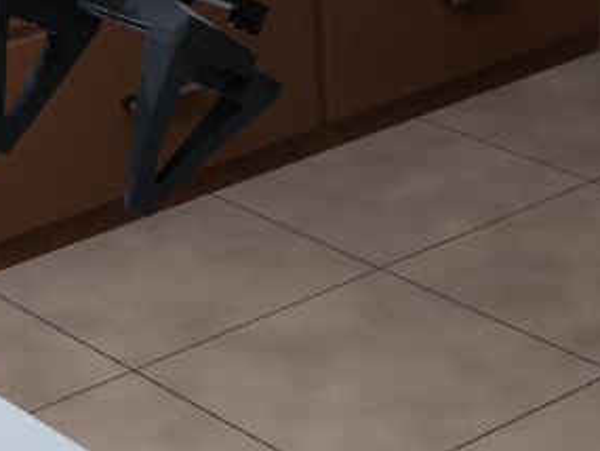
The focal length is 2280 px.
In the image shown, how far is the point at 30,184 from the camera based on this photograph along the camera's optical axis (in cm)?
296.6

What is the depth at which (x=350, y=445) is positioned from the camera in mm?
2544

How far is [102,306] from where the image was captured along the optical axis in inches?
113.73

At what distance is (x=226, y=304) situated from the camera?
2.881 metres

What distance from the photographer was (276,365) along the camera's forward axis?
2.725m

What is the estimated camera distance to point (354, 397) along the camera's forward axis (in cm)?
264.6

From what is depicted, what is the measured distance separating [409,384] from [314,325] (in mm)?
194

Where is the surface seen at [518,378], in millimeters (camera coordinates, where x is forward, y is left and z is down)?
(2674, -254, 177)

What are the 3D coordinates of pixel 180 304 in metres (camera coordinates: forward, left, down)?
(2.886, 0.152, 0.100)

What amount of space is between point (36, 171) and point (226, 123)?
6.688 ft

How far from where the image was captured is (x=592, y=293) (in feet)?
9.413

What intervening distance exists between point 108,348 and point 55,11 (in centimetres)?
177.8

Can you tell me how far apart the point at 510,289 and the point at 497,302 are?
0.039 metres

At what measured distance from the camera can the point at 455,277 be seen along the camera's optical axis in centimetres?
292.8

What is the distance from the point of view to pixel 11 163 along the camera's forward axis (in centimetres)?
293.5

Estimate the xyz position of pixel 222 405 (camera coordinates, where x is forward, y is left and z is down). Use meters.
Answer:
(2.639, 0.090, 0.208)
